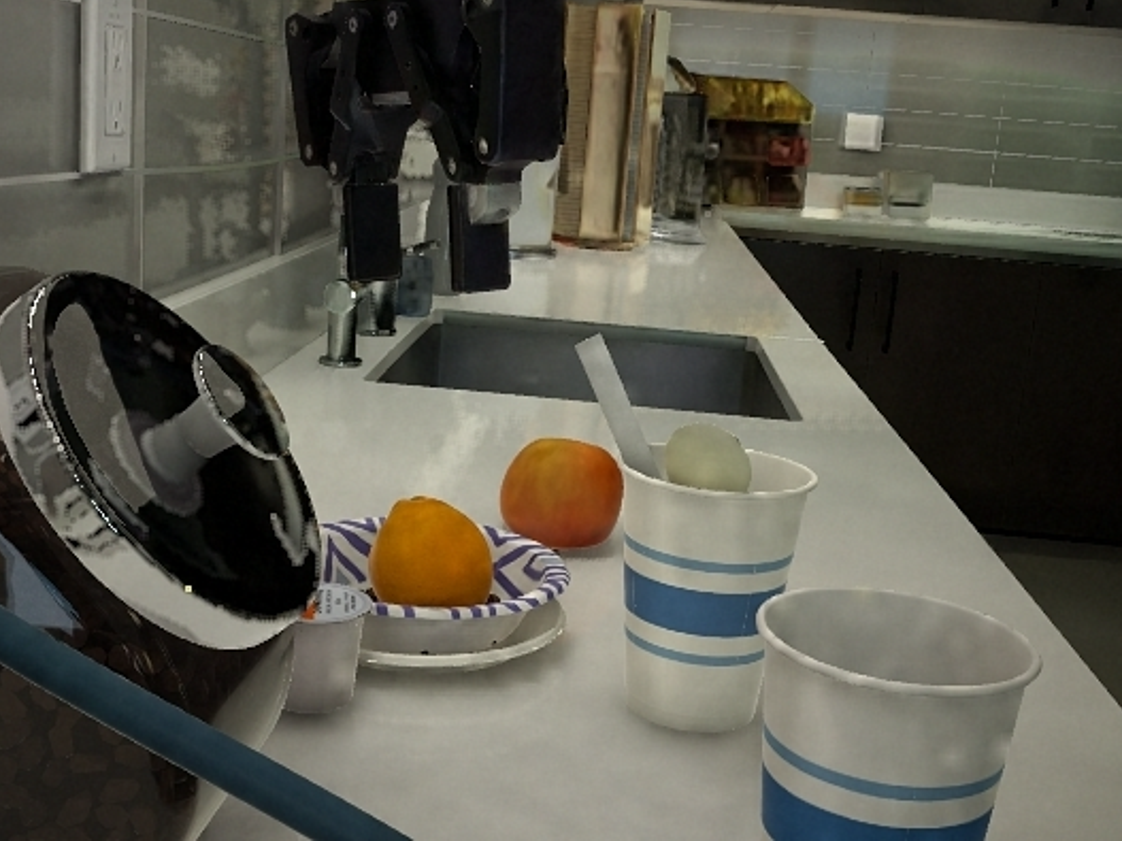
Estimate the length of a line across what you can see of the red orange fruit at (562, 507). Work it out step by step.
Real size ≈ 6.7 cm
Edges: (562, 439), (562, 549)
Size in the image = 549 − 439 = 110 px
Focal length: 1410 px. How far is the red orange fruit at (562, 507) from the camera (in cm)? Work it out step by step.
Distance = focal length × real size / size in the image = 1410 × 6.7 / 110 = 85.9 cm
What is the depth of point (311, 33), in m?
0.540
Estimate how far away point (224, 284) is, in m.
1.175
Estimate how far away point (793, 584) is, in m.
0.837
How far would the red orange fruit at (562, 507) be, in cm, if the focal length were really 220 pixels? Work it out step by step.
Distance = focal length × real size / size in the image = 220 × 6.7 / 110 = 13.4 cm
